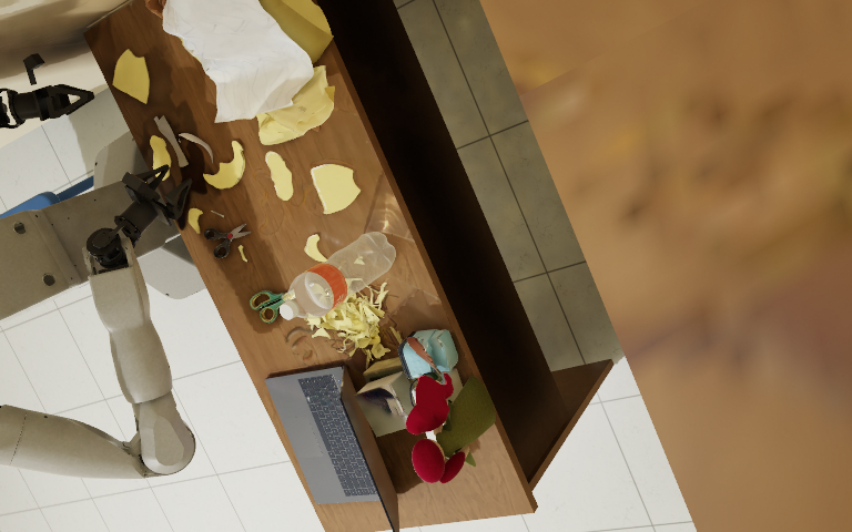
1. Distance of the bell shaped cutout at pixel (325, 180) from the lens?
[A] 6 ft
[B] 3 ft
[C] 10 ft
[A]
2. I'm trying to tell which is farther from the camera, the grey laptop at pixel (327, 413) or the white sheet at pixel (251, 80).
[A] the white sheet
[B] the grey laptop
[B]
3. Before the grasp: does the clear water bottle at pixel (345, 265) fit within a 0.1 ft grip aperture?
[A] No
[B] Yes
[A]
